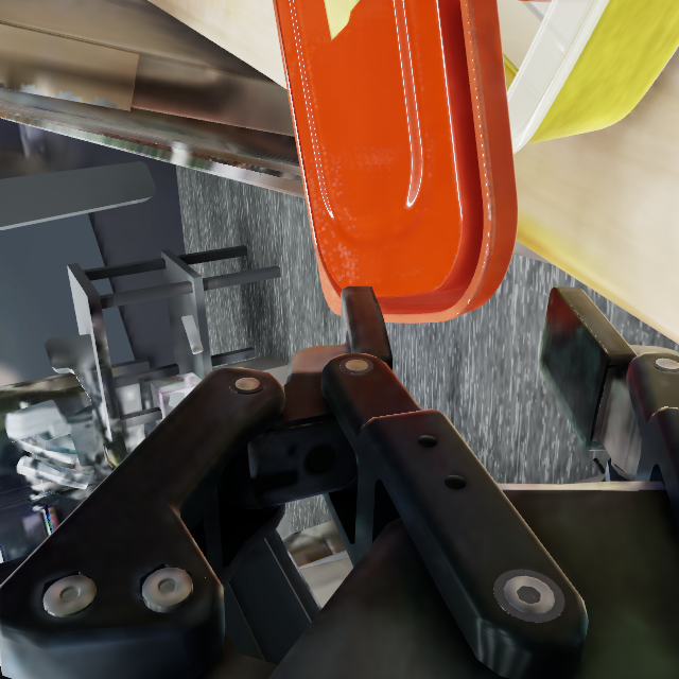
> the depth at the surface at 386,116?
about 0.222 metres
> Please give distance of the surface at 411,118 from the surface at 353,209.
about 0.049 metres
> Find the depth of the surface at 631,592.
about 0.081 metres
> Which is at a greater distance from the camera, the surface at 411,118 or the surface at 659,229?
the surface at 659,229
